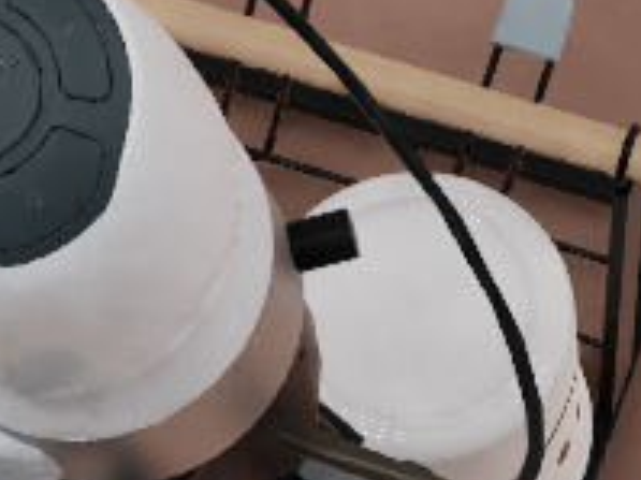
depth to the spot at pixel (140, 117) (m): 1.39
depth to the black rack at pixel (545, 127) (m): 1.81
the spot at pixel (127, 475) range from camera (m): 1.53
